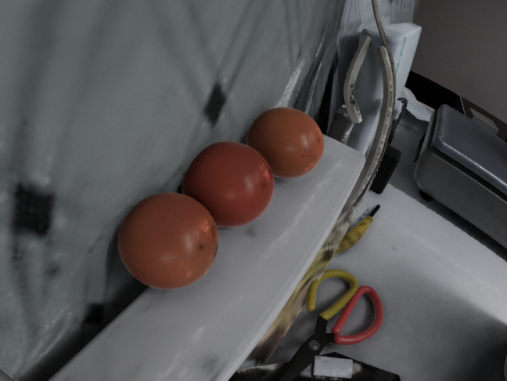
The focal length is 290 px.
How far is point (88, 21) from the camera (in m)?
0.074
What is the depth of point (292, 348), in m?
0.250
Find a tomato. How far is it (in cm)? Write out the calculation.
Pixel: (242, 184)
Endpoints: (199, 152), (262, 213)
Apparent span = sqrt((262 - 199)^2 + (213 - 152)^2) = 88 px
True span ≈ 5.2 cm
Depth = focal length * true span / apparent span = 290 * 5.2 / 88 = 17.1 cm
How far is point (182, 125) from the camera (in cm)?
14.6
